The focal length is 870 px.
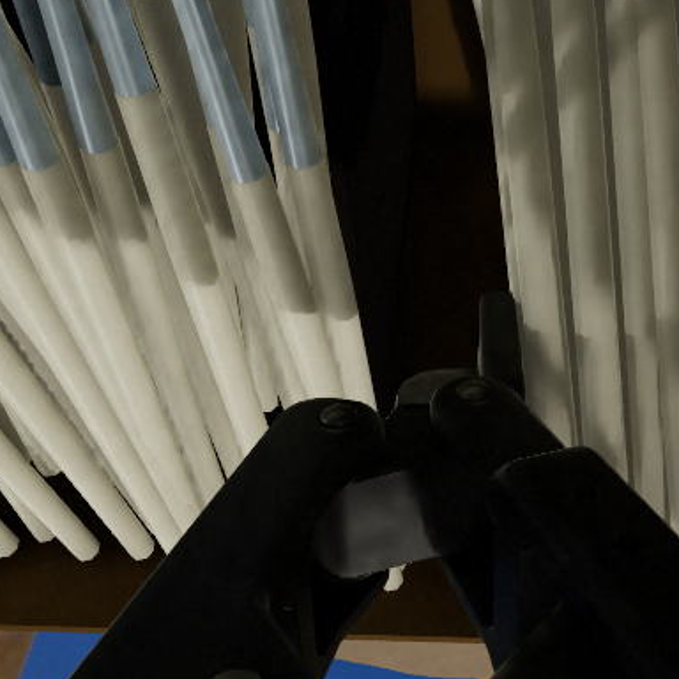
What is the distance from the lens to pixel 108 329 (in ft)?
0.55

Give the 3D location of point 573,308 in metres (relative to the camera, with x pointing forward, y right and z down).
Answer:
(0.137, 0.038, -0.005)

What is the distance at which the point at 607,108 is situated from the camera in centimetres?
13.7

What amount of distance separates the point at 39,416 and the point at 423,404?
0.336ft

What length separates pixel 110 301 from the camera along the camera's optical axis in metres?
0.16

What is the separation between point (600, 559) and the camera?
80 mm

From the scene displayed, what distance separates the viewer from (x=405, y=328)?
0.29m

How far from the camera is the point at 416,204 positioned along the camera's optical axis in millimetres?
327

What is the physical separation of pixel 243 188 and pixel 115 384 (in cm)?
6.5

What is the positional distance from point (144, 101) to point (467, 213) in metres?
0.20

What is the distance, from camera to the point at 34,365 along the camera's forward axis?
0.20m

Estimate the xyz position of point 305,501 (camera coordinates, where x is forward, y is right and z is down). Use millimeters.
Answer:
(100, -3, 18)

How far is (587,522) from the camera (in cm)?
8.4

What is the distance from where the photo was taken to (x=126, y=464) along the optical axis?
0.20 meters

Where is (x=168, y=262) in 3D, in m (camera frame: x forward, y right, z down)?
(0.179, -0.033, -0.016)
